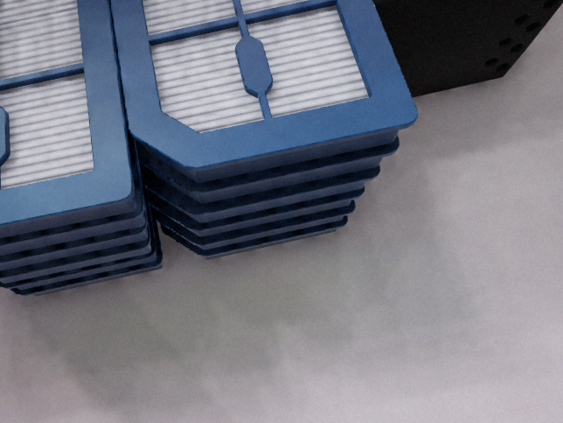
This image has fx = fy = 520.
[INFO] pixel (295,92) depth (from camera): 0.166 m
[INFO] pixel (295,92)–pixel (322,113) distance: 0.013 m
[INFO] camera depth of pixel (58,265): 0.197 m
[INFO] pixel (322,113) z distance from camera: 0.160 m
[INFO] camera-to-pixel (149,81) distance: 0.162 m
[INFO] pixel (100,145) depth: 0.153 m
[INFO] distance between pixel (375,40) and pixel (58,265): 0.143 m
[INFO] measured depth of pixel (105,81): 0.161 m
